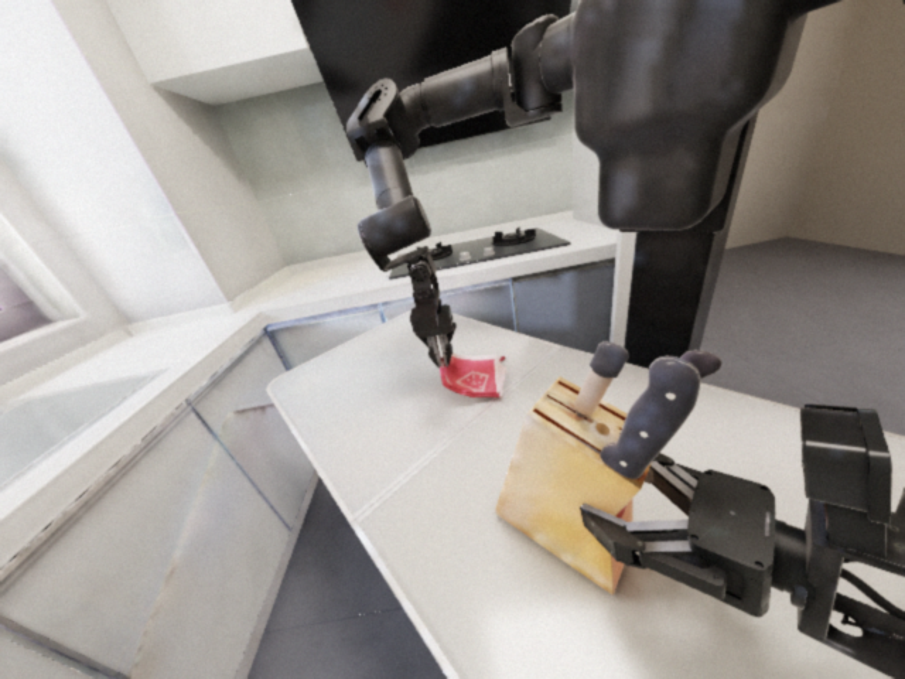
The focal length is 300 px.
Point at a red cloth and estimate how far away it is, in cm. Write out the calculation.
Location: (473, 381)
Edge pixels: (440, 373), (504, 377)
Span in pixels = sqrt((504 - 440)^2 + (377 - 373)^2) = 64 px
Physical span ≈ 14.8 cm
Distance = focal length * physical span / span in pixels = 300 * 14.8 / 64 = 69.4 cm
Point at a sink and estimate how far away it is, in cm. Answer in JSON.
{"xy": [23, 447], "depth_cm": 78.5}
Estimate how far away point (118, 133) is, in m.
0.905
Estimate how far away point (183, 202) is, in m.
1.054
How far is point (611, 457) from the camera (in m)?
0.246
